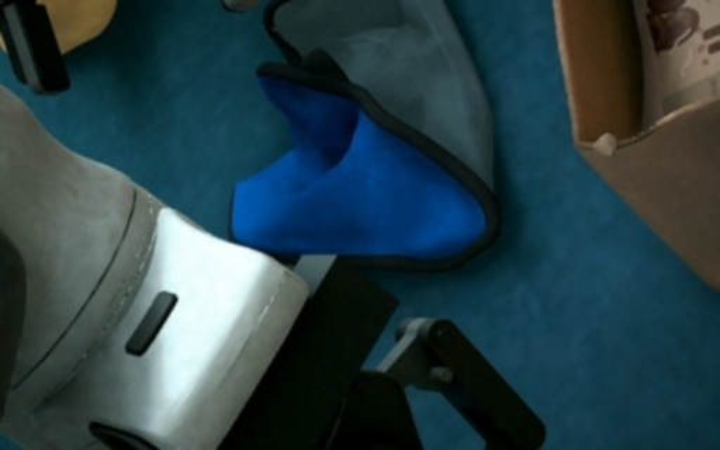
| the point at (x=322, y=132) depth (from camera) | 107.0 cm |
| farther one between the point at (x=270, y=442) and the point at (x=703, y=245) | The point at (x=703, y=245) |
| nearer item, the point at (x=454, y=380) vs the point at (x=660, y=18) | The point at (x=454, y=380) |
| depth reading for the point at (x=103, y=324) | 66.3 cm |
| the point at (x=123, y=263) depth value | 66.7 cm |
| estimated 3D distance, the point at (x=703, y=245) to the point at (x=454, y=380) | 19.2 cm |
